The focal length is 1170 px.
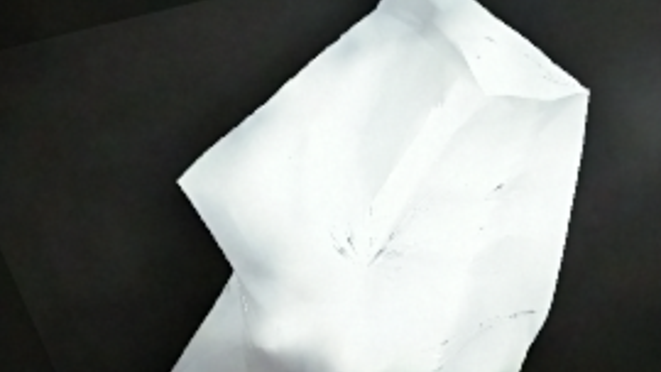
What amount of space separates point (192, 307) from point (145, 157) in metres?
0.034

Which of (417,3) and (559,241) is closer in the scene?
(417,3)

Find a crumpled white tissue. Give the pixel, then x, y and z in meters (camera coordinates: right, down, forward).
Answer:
(407,255), at (0.014, 0.013, 0.212)

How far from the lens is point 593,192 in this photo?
0.223 meters

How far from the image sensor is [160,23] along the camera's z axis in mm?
212

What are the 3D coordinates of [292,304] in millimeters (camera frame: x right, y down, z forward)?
(-7, 21, 205)

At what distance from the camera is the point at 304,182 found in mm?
203

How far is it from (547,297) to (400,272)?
0.112 feet

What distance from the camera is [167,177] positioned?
8.86 inches

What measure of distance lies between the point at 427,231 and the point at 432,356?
2.4 centimetres

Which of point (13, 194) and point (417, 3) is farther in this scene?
point (13, 194)

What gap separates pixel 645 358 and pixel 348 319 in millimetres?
72

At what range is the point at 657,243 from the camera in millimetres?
227

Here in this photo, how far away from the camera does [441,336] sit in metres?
0.216

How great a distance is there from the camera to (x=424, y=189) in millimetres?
207

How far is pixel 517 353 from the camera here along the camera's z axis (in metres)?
0.233

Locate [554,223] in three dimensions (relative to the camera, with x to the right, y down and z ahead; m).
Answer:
(0.043, 0.007, 0.221)
